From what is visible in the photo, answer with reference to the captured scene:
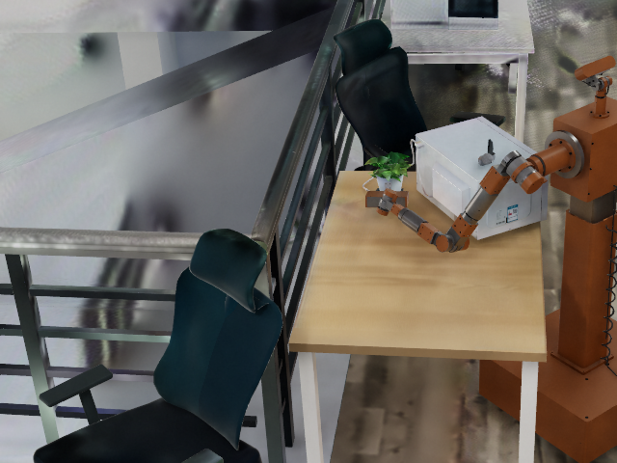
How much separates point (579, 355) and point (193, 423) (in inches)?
58.88

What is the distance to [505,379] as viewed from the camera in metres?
4.270

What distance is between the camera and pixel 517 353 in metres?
3.503

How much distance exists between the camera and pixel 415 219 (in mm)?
3927

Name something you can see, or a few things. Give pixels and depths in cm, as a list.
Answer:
- potted plant (383,172): 426.0 cm
- swivel chair (226,302): 362.4 cm

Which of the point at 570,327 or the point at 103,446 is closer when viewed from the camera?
the point at 103,446

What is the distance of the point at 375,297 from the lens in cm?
382.0

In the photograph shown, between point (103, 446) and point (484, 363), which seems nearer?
point (103, 446)

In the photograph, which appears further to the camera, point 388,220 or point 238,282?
point 388,220

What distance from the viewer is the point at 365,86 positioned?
5.253m

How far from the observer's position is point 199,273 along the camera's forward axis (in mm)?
3641

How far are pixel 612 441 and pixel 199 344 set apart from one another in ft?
5.259

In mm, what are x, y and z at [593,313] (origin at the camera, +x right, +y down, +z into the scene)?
(1052, 301, 4092)

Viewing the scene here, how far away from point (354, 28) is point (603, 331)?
1883 millimetres

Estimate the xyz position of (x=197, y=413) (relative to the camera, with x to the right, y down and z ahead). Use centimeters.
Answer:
(-37.5, 61.1, 372.9)

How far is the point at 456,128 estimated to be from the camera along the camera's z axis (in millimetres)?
4328

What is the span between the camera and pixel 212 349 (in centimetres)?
363.0

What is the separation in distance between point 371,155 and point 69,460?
2.090 meters
